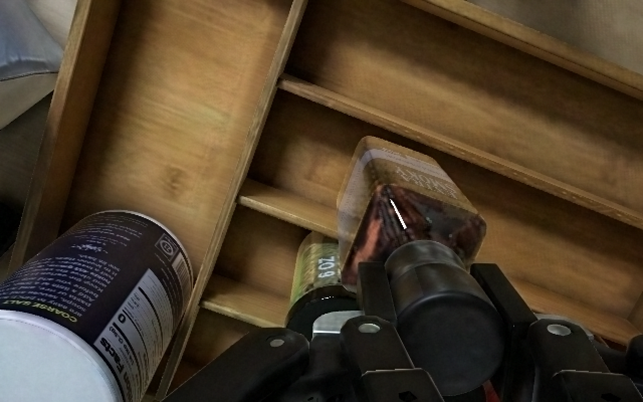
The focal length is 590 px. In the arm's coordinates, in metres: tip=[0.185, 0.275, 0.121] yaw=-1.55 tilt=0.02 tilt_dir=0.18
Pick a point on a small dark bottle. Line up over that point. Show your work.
Small dark bottle: at (408, 203)
Going straight down, the gripper lands at: (409, 258)
Error right in the image ~ -0.003 m
Error up in the image ~ 0.021 m
Image right, in the arm's axes = (cos(yaw), sin(yaw)) = (cos(-1.55), sin(-1.55)) = (0.021, -1.000)
Image up, in the arm's axes = (-sin(yaw), cos(yaw)) = (1.000, 0.021)
Move = error right * image right + error up * image up = -0.003 * (0.021, -1.000) + 0.021 * (1.000, 0.021) = (0.021, 0.003) m
Target = tip + move = (0.185, 0.275) + (0.021, 0.003) = (0.206, 0.278) m
Length of the move = sqrt(0.021**2 + 0.003**2) = 0.021 m
Lined up before moving (within 0.02 m)? 0.021 >= 0.02, so no
